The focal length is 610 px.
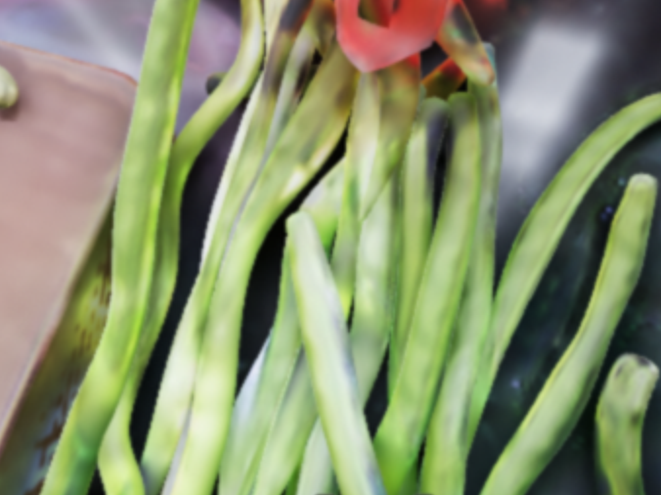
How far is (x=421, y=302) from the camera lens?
0.14 meters

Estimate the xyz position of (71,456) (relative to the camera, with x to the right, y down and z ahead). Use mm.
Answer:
(-54, 44, 136)

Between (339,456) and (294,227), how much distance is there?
53mm

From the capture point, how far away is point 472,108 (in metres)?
0.15

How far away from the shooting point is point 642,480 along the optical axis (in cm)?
14.1

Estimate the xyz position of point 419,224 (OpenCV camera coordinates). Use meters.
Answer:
(0.022, -0.006, 0.146)

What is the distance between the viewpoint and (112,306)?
0.469 ft

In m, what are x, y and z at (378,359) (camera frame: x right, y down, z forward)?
(0.012, 0.026, 0.146)

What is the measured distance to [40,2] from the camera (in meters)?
0.19

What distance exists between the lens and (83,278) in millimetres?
142

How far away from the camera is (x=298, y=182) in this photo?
14.9cm

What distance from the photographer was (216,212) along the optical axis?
0.508 feet

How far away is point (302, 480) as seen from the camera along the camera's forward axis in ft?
0.44
